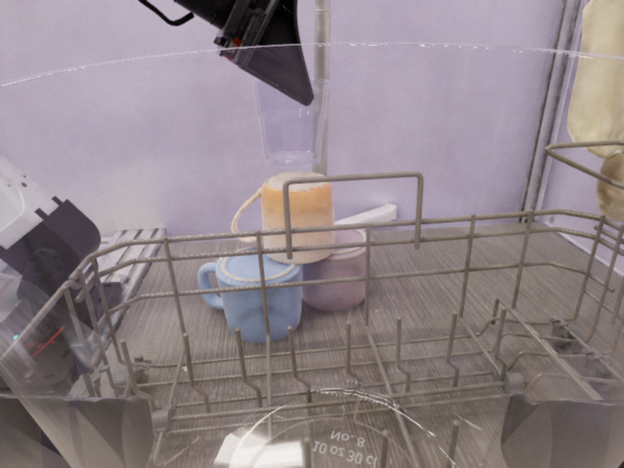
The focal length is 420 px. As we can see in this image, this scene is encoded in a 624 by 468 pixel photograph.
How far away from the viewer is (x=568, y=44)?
2.346 ft

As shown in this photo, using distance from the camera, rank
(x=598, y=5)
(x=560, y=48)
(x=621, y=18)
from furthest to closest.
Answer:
(x=560, y=48)
(x=598, y=5)
(x=621, y=18)

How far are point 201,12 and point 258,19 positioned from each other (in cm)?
7.1

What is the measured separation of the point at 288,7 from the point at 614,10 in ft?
1.015

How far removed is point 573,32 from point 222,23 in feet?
2.060

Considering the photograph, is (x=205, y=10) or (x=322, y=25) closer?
(x=205, y=10)

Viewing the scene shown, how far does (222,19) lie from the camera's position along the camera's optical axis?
1.288 ft

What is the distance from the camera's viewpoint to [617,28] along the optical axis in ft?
1.287

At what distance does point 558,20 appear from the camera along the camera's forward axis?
0.710 meters

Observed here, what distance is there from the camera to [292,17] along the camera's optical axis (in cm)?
37.2

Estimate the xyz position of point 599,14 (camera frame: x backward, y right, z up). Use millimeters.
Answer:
(-412, 284, 217)

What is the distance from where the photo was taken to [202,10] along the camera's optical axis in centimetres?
38.7

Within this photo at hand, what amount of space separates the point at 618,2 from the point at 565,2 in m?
0.379

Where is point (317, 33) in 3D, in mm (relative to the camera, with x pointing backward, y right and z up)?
(-567, 7, 273)

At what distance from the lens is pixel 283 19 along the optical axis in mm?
381

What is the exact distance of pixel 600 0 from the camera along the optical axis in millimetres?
409

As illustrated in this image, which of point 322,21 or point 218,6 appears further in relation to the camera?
point 322,21

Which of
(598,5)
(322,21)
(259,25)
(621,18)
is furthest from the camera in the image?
(322,21)

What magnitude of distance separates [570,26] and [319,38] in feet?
1.466

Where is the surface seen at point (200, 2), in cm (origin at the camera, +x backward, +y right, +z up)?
(-38.0, -10.2, 21.1)

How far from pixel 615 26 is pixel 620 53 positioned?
2.7 cm

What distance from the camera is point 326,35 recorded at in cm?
56.7

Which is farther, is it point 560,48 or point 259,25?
point 560,48
